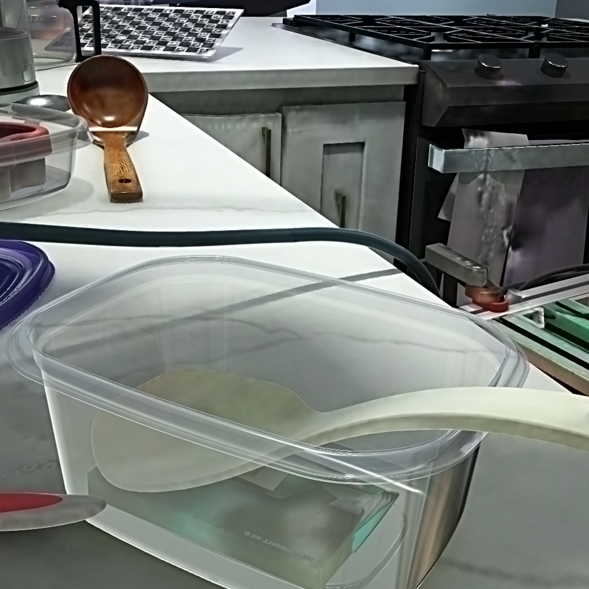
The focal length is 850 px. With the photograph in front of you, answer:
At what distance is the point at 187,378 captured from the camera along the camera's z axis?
1.053 feet

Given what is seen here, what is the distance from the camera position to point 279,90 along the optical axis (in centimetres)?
139.4

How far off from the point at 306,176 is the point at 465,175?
27.0 cm

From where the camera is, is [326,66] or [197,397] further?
[326,66]

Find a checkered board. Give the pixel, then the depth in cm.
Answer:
(156, 27), 147.9 cm

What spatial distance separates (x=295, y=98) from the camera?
141.0 cm

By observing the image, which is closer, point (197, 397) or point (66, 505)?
point (66, 505)

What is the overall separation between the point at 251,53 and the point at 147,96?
715 mm

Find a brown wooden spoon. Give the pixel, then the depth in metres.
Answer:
(104, 100), 0.853 metres

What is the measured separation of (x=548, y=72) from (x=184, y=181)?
0.981 meters

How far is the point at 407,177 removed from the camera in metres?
1.525

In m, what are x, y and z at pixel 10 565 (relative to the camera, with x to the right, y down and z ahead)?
(-0.088, 0.084, 0.271)

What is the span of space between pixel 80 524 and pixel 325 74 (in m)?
1.170

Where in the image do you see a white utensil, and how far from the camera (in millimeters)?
(518, 413), 205 millimeters

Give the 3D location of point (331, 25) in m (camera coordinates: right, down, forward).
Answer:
(0.078, -0.567, 1.787)

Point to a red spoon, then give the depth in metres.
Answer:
[57, 508], 0.266 metres

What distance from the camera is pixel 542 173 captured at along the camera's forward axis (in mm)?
1493

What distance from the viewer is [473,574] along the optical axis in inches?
10.70

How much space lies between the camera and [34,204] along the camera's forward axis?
0.625 metres

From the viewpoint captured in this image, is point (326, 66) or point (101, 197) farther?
point (326, 66)

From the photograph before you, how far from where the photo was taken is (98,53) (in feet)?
4.292
